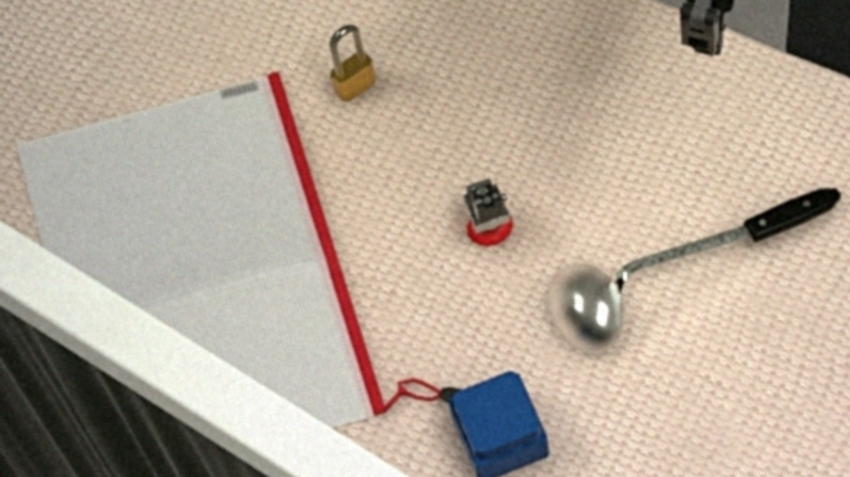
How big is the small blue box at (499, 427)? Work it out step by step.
Real size ≈ 7.4 cm
Opposite edges: (481, 382), (516, 469)
Apparent size = √((516 − 481)² + (469 − 382)²) = 94 px
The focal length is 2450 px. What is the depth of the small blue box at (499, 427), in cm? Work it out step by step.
Depth = focal length × real size / apparent size = 2450 × 7.4 / 94 = 192.9 cm
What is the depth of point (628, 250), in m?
1.957
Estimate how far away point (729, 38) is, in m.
2.039
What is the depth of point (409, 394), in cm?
190.4
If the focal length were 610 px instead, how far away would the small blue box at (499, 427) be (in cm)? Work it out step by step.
Depth = focal length × real size / apparent size = 610 × 7.4 / 94 = 48.0 cm
